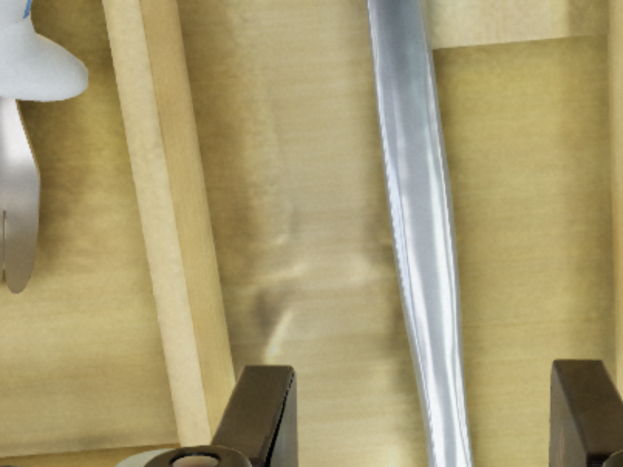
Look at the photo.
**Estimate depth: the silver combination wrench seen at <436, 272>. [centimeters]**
25.2 cm.

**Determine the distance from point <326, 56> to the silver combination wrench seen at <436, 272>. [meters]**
0.044 m.

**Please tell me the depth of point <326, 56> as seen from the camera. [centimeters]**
24.5 cm.

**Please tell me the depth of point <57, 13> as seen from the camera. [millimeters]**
244 mm.

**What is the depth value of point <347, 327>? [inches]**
10.4 in.

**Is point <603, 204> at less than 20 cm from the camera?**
No.

